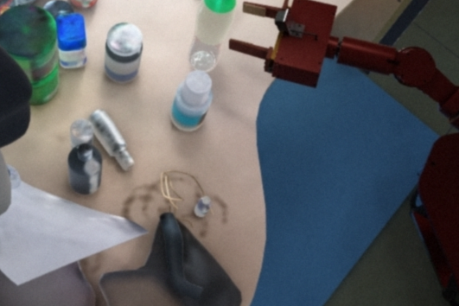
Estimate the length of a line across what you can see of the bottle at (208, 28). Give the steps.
Physical size ~ 5.6 cm
Opposite edges: (195, 25), (227, 34)
Size in pixels = sqrt((227 - 195)**2 + (34 - 25)**2) = 33 px
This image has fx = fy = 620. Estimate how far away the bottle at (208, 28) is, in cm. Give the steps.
Distance from the camera = focal length * physical size / size in pixels = 620 * 5.6 / 33 = 105.2 cm
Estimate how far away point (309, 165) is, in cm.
190.7
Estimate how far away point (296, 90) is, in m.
2.029
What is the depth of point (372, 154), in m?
1.957
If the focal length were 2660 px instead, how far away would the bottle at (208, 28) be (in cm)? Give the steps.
Distance from the camera = focal length * physical size / size in pixels = 2660 * 5.6 / 33 = 451.4 cm
